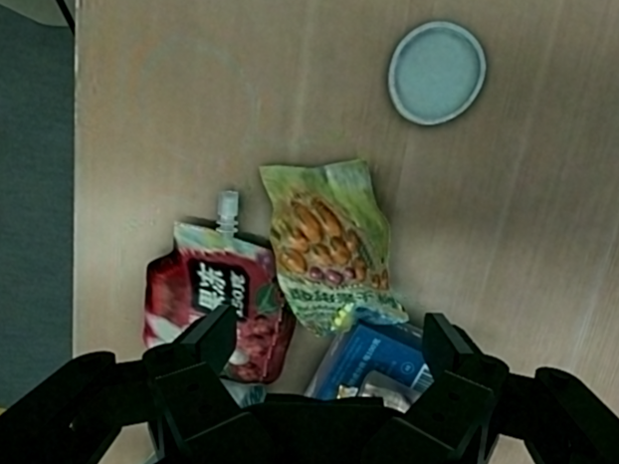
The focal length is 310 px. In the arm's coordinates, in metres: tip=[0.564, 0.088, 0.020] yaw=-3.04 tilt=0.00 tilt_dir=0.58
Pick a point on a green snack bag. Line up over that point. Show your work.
Green snack bag: at (309, 224)
Going straight down, the gripper lands at: (334, 274)
Offset right in the picture ~ -0.021 m
Offset up in the picture ~ 0.033 m
Picture right, in the arm's axes = (cos(yaw), sin(yaw)) = (cos(-3.04), sin(-3.04)) = (-0.995, -0.101)
Picture up, in the arm's axes = (-sin(yaw), cos(yaw)) = (0.101, -0.995)
Move = offset right * picture right + offset up * picture up = -0.021 * (-0.995, -0.101) + 0.033 * (0.101, -0.995) = (0.024, -0.031) m
Goal = tip + move = (0.564, 0.088) + (0.024, -0.031) = (0.588, 0.057) m
Distance to move = sqrt(0.024**2 + (-0.031)**2) = 0.039 m
Lined up before the move (within 0.02 m)? 0.039 >= 0.02, so no
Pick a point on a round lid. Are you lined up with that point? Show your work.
Round lid: at (425, 73)
Going straight down, the gripper lands at: (334, 274)
Offset right in the picture ~ 0.062 m
Offset up in the picture ~ 0.149 m
Picture right, in the arm's axes = (cos(yaw), sin(yaw)) = (cos(-3.04), sin(-3.04)) = (-0.995, -0.101)
Picture up, in the arm's axes = (-sin(yaw), cos(yaw)) = (0.101, -0.995)
Move = offset right * picture right + offset up * picture up = 0.062 * (-0.995, -0.101) + 0.149 * (0.101, -0.995) = (-0.047, -0.155) m
Goal = tip + move = (0.564, 0.088) + (-0.047, -0.155) = (0.517, -0.067) m
Distance to move = sqrt((-0.047)**2 + (-0.155)**2) = 0.162 m
Lined up (within 0.02 m)? 0.162 >= 0.02, so no
